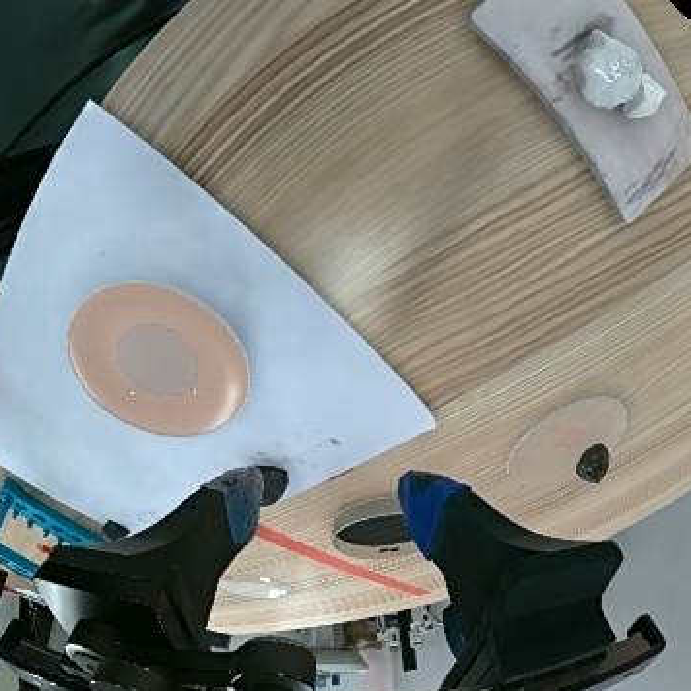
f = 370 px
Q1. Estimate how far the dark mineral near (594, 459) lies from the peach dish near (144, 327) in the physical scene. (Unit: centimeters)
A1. 27.2

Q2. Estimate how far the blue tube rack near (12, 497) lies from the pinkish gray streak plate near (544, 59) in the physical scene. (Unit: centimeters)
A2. 44.9

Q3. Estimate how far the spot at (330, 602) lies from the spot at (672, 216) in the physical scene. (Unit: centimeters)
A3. 53.3

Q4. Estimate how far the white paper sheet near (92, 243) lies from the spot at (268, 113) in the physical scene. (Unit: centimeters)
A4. 8.2

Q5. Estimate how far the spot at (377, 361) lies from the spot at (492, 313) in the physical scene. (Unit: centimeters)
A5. 5.5

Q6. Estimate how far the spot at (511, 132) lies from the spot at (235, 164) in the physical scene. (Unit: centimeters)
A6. 9.4

